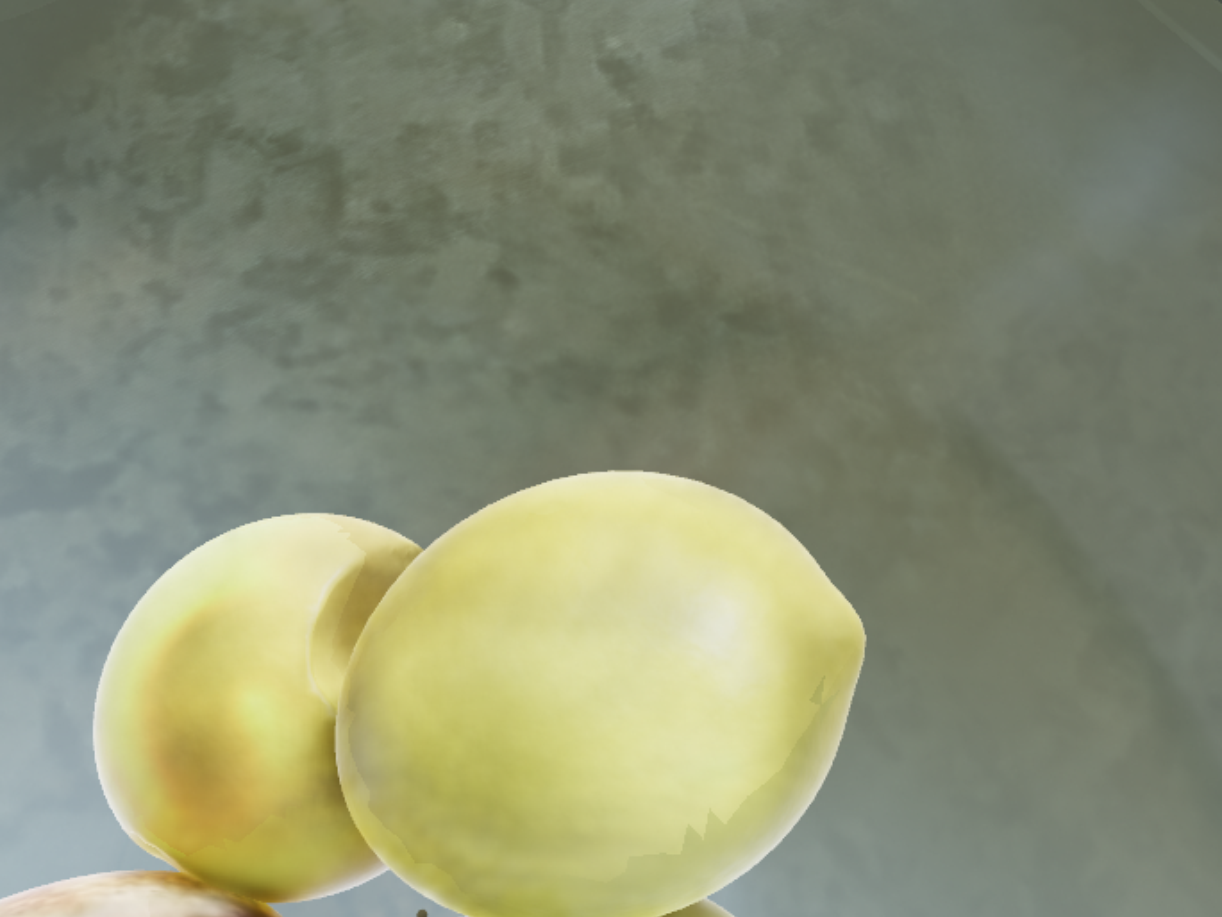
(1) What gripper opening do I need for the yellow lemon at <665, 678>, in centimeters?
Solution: 6.2
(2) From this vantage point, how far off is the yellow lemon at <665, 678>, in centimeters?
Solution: 9.5
